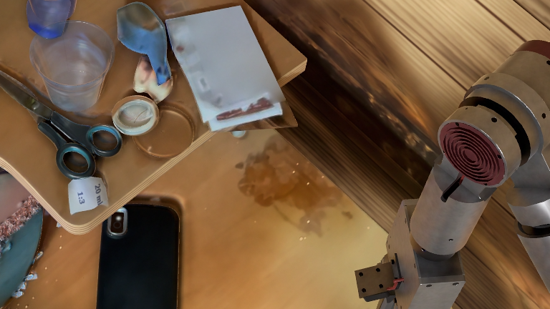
Q1. Tell me the distance from the camera to point (122, 13). Measure in mm.
A1. ~1157mm.

Q2. Say the depth of the clear plastic cup at pixel (87, 55). Measure in mm.
A2. ~1107mm.

Q3. How far off is the clear round lid at pixel (166, 142) from whoever took this picture? Measure in mm.
A3. ~1092mm.

Q4. Depth reading at the white paper label at pixel (81, 199)? Measure in mm.
A4. ~1049mm.

Q5. Which is farther out, point (5, 212) or point (530, 69)?
A5. Point (5, 212).

